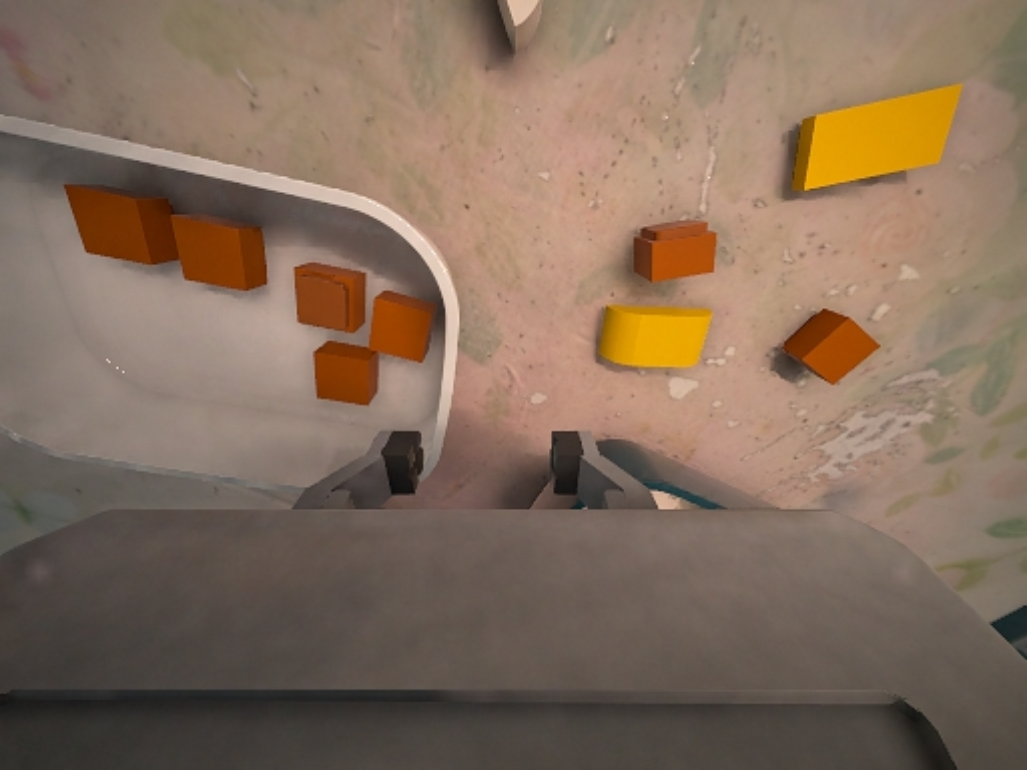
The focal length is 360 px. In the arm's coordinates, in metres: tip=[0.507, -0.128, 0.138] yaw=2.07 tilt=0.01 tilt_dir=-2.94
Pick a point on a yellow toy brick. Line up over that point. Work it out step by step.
Yellow toy brick: pixel (899, 119)
Spot straight below the gripper: (497, 343)
Error right in the image ≈ 0.193 m
Error up in the image ≈ 0.119 m
Image right, in the arm's axes = (cos(yaw), sin(yaw)) = (cos(2.07), sin(2.07)) = (-0.479, 0.878)
Image up, in the arm's axes = (-sin(yaw), cos(yaw)) = (-0.878, -0.479)
Move = error right * image right + error up * image up = 0.193 * (-0.479, 0.878) + 0.119 * (-0.878, -0.479) = (-0.197, 0.112) m
Target = tip + move = (0.507, -0.128) + (-0.197, 0.112) = (0.310, -0.016) m
Distance to move = sqrt((-0.197)^2 + 0.112^2) = 0.227 m
Lined up before the move (within 0.02 m)? 0.227 >= 0.02, so no
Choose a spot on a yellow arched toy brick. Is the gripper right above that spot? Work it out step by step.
Yellow arched toy brick: pixel (622, 333)
Spot straight below the gripper: (497, 343)
Error right in the image ≈ 0.075 m
Error up in the image ≈ 0.015 m
Image right, in the arm's axes = (cos(yaw), sin(yaw)) = (cos(2.07), sin(2.07)) = (-0.479, 0.878)
Image up, in the arm's axes = (-sin(yaw), cos(yaw)) = (-0.878, -0.479)
Move = error right * image right + error up * image up = 0.075 * (-0.479, 0.878) + 0.015 * (-0.878, -0.479) = (-0.049, 0.059) m
Target = tip + move = (0.507, -0.128) + (-0.049, 0.059) = (0.458, -0.069) m
Distance to move = sqrt((-0.049)^2 + 0.059^2) = 0.077 m
Lined up (within 0.02 m)? 0.077 >= 0.02, so no
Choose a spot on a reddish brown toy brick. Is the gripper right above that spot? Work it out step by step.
Reddish brown toy brick: pixel (662, 253)
Spot straight below the gripper: (497, 343)
Error right in the image ≈ 0.085 m
Error up in the image ≈ 0.061 m
Image right, in the arm's axes = (cos(yaw), sin(yaw)) = (cos(2.07), sin(2.07)) = (-0.479, 0.878)
Image up, in the arm's axes = (-sin(yaw), cos(yaw)) = (-0.878, -0.479)
Move = error right * image right + error up * image up = 0.085 * (-0.479, 0.878) + 0.061 * (-0.878, -0.479) = (-0.094, 0.045) m
Target = tip + move = (0.507, -0.128) + (-0.094, 0.045) = (0.413, -0.083) m
Distance to move = sqrt((-0.094)^2 + 0.045^2) = 0.104 m
Lined up (within 0.02 m)? 0.104 >= 0.02, so no
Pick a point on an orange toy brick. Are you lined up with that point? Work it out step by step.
Orange toy brick: pixel (333, 287)
Spot straight below the gripper: (497, 343)
Error right in the image ≈ -0.085 m
Error up in the image ≈ 0.042 m
Image right, in the arm's axes = (cos(yaw), sin(yaw)) = (cos(2.07), sin(2.07)) = (-0.479, 0.878)
Image up, in the arm's axes = (-sin(yaw), cos(yaw)) = (-0.878, -0.479)
Move = error right * image right + error up * image up = -0.085 * (-0.479, 0.878) + 0.042 * (-0.878, -0.479) = (0.004, -0.095) m
Target = tip + move = (0.507, -0.128) + (0.004, -0.095) = (0.511, -0.223) m
Distance to move = sqrt(0.004^2 + (-0.095)^2) = 0.095 m
Lined up (within 0.02 m)? 0.095 >= 0.02, so no
